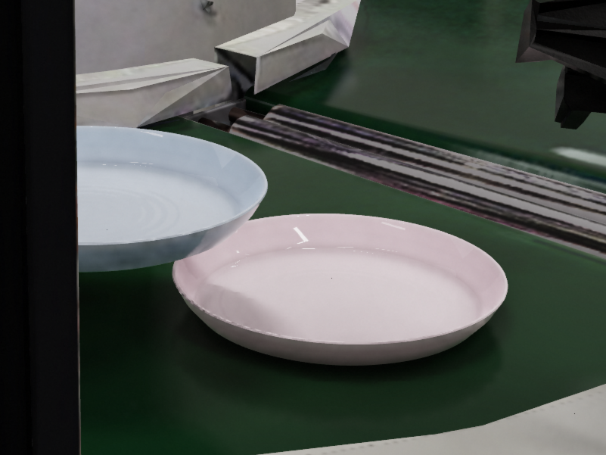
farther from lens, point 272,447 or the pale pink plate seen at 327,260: The pale pink plate seen at 327,260
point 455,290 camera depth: 95.1cm
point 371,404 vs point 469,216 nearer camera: Point 371,404
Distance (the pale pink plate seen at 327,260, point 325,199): 11.3cm
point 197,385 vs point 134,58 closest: Point 197,385
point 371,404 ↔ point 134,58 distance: 95.5cm
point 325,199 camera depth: 109.1cm
